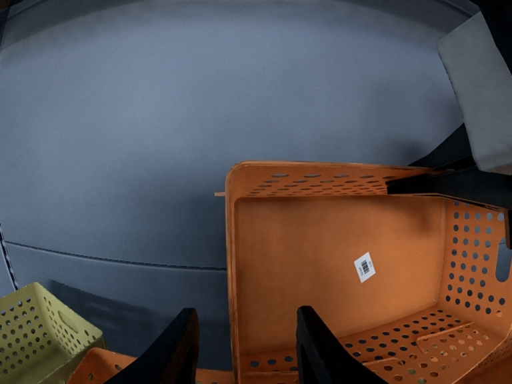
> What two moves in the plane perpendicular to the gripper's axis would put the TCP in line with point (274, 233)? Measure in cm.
2.1 cm right / 3.0 cm down
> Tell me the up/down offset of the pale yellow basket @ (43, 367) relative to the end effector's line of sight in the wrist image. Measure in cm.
22.3 cm down
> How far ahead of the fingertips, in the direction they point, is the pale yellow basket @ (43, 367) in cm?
2.3 cm
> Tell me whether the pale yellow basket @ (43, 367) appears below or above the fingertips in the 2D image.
below
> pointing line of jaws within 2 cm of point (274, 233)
no
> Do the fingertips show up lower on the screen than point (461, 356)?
no
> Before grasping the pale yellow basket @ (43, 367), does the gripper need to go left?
yes
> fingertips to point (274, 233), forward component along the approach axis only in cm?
10.9 cm
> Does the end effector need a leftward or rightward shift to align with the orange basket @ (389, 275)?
right
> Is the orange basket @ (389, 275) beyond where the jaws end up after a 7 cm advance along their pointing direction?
yes
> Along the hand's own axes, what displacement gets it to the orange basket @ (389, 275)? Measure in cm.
14.5 cm right / 8.8 cm down / 10.5 cm forward
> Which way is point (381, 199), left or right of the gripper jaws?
right
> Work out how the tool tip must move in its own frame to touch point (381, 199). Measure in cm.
13.1 cm right / 1.4 cm down / 13.7 cm forward
